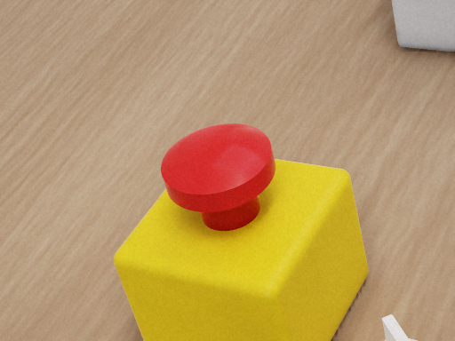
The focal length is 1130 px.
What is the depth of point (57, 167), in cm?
55.7
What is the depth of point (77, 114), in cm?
59.0
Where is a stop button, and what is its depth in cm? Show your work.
Pixel: (209, 246)
Opposite edges: (131, 232), (361, 232)
Span in the image = 361 − 131 = 230 px
Physical span ≈ 8.7 cm
Depth = focal length × physical span / span in the image = 1130 × 8.7 / 230 = 42.7 cm
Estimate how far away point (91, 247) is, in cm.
50.2
